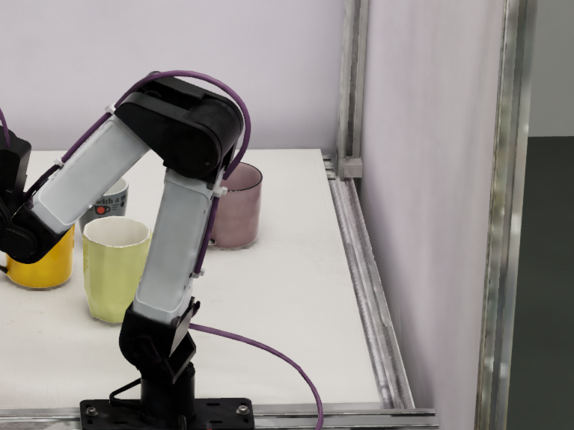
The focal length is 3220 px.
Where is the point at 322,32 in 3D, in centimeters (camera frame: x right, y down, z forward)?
(4.9, -24.9, 440.2)

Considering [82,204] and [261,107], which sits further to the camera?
[261,107]

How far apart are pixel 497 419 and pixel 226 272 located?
730 millimetres

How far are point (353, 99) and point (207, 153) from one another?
0.932m

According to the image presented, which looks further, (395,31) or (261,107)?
(261,107)

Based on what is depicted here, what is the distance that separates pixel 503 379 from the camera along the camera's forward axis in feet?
11.234

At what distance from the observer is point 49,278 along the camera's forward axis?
4023mm

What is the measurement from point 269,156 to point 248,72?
0.391ft

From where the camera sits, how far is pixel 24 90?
14.427 feet

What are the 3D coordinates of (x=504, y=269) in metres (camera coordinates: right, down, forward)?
(0.227, 0.057, 3.374)

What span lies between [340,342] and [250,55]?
611 mm

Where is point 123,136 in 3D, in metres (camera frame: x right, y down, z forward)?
(-0.181, -0.087, 3.562)

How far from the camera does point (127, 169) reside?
360.0 cm

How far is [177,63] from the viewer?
173.31 inches

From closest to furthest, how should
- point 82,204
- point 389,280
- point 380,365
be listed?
point 82,204, point 380,365, point 389,280

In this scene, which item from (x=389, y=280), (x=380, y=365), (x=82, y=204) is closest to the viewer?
(x=82, y=204)

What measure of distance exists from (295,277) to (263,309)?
0.325 feet

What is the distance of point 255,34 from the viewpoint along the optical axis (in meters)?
4.393

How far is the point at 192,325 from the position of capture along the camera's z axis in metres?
3.768

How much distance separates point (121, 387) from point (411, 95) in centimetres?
51.8

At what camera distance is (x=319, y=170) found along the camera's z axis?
14.359ft

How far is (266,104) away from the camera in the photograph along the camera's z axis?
4443 mm
